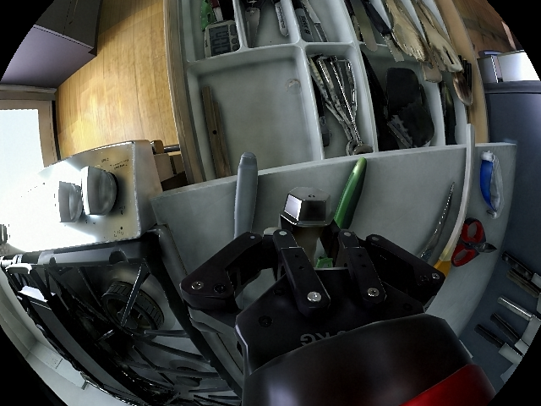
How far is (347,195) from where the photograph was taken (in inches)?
7.71

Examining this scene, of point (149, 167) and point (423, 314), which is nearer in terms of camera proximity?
point (423, 314)

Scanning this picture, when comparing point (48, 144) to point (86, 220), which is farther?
point (48, 144)

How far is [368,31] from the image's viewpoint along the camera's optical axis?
240 mm

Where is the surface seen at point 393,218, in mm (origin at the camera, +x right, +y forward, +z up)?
(152, 220, -19)

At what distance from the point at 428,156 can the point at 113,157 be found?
382 mm

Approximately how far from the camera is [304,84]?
28.9 centimetres

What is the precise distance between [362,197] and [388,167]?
0.047m

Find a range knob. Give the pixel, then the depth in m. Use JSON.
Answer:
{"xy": [96, 193], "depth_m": 0.163}

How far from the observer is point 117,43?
793 mm

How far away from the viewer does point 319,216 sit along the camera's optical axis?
0.137 meters

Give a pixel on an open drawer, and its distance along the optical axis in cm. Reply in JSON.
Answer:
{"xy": [183, 105], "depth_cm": 25.2}

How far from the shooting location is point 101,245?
20.8 cm

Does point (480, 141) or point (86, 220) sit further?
point (480, 141)

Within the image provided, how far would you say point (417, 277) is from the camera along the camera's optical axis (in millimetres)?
81

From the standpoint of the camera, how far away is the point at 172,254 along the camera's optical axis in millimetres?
209

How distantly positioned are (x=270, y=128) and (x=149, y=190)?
0.724ft

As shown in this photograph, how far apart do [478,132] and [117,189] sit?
67.5 centimetres

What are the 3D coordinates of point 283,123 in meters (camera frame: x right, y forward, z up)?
(0.022, 0.331, 0.135)
